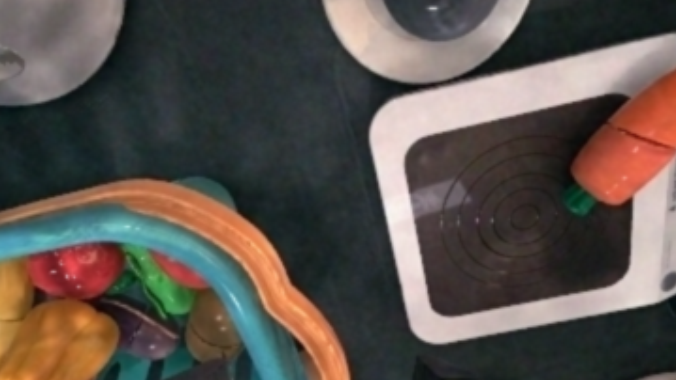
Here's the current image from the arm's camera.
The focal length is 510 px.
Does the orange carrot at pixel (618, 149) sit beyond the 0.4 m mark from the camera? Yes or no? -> No.
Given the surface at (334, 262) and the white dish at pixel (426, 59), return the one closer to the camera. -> The white dish at pixel (426, 59).
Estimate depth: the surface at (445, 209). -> 0.265 m.
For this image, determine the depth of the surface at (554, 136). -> 0.249 m.
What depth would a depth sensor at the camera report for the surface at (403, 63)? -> 0.261 m.
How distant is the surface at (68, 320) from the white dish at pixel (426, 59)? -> 0.227 m.
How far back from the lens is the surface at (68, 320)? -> 0.258 m.
